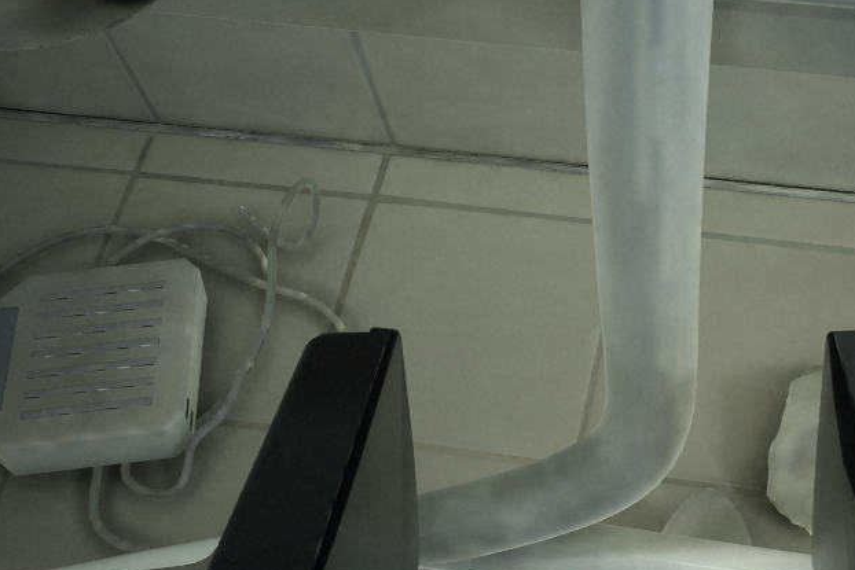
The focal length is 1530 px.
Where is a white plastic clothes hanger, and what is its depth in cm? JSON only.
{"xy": [516, 543], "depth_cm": 13.4}
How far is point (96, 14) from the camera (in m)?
0.060
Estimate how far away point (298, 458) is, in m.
0.096
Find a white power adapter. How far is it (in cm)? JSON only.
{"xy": [123, 363], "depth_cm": 58.3}
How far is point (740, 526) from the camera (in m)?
0.536
